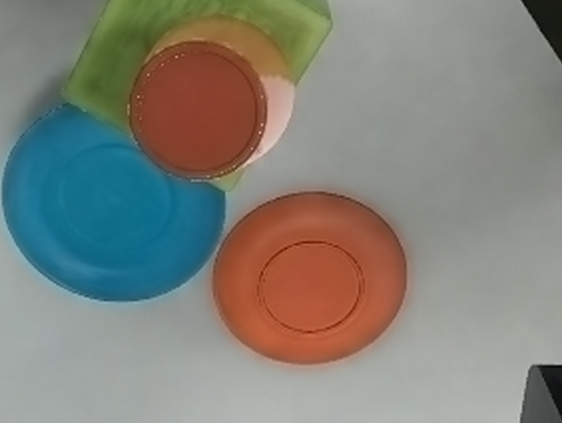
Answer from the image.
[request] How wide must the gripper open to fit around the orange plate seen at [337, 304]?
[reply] Approx. 9.6 cm.
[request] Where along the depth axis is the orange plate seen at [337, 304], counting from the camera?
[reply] Approx. 55.2 cm.
